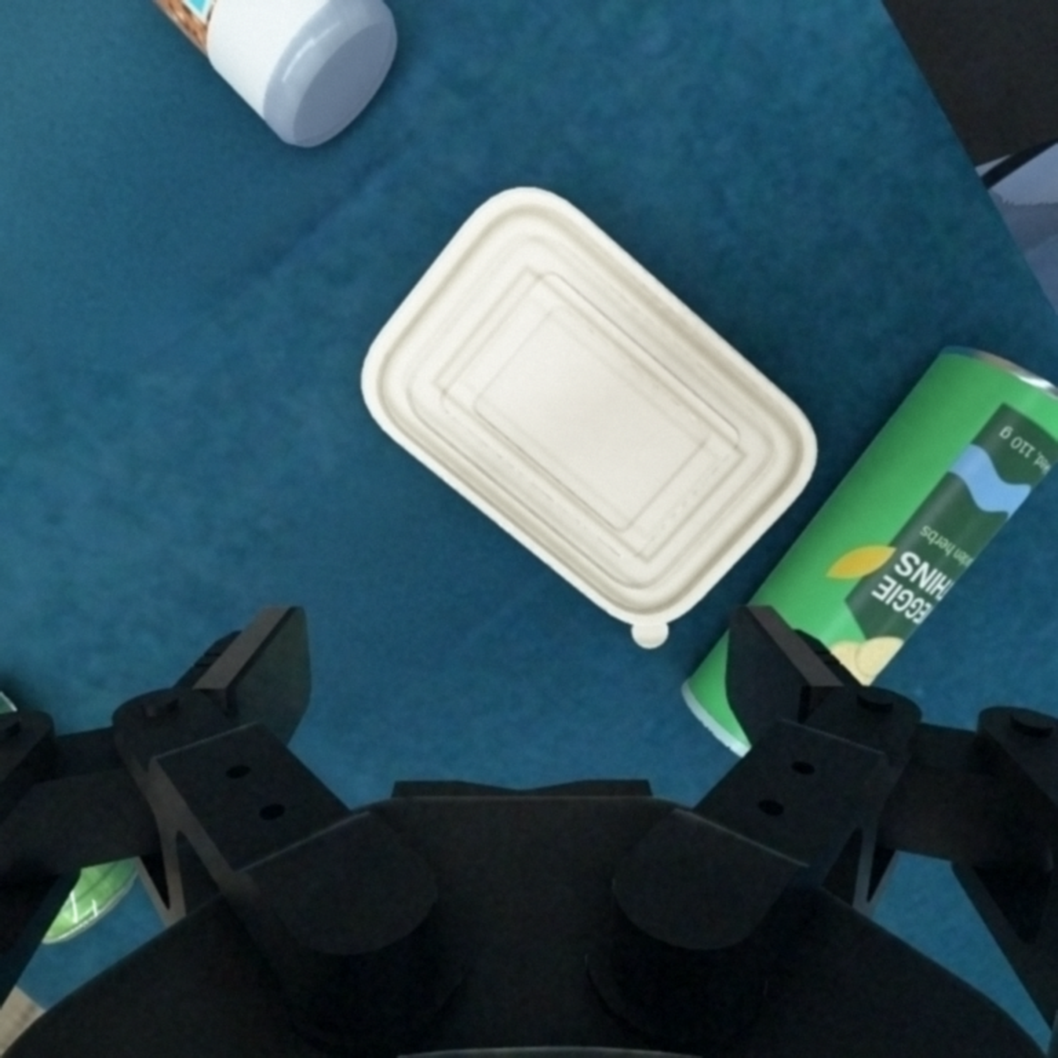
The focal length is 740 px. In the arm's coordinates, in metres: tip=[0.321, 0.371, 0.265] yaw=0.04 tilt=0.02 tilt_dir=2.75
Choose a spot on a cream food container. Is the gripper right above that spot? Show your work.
Cream food container: pixel (616, 409)
Going straight down, the gripper lands at: (524, 475)
Offset right in the picture ~ 0.040 m
Offset up in the picture ~ 0.029 m
Picture right, in the arm's axes = (cos(yaw), sin(yaw)) = (cos(0.04), sin(0.04)) = (0.999, 0.040)
Picture up, in the arm's axes = (-sin(yaw), cos(yaw)) = (-0.040, 0.999)
Move = offset right * picture right + offset up * picture up = 0.040 * (0.999, 0.040) + 0.029 * (-0.040, 0.999) = (0.039, 0.031) m
Target = tip + move = (0.321, 0.371) + (0.039, 0.031) = (0.360, 0.402) m
Distance to move = sqrt(0.039**2 + 0.031**2) = 0.050 m
Lined up (within 0.02 m)? 0.050 >= 0.02, so no
